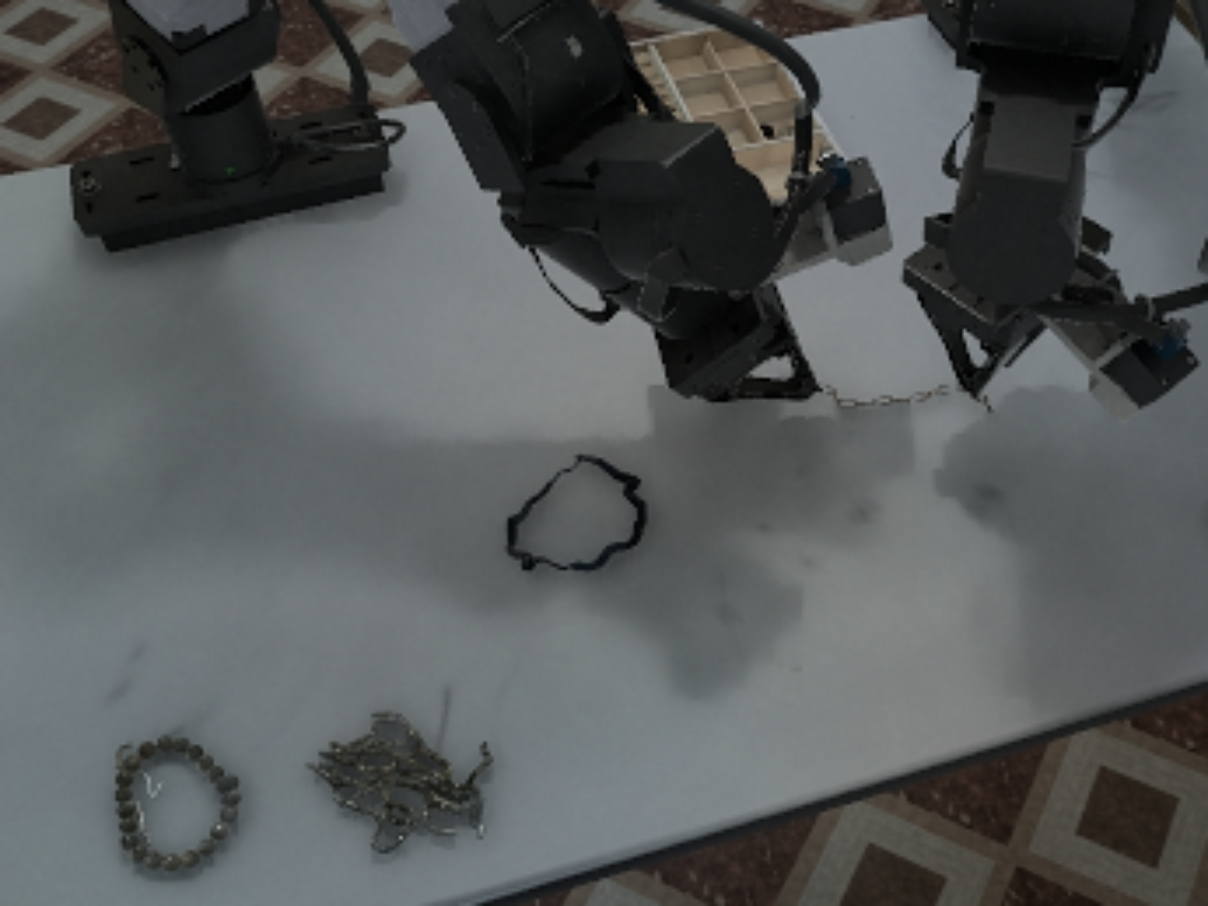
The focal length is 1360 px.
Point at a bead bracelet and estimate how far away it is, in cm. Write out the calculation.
Location: (134, 760)
Edge pixels: (115, 810), (238, 793)
Apparent span = sqrt((238 - 115)^2 + (810 - 793)^2) = 124 px
Actual span ≈ 5.5 cm
Depth = focal length * actual span / apparent span = 1360 * 5.5 / 124 = 60.3 cm
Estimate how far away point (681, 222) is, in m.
0.587
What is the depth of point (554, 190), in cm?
64.3
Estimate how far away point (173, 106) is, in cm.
81.7
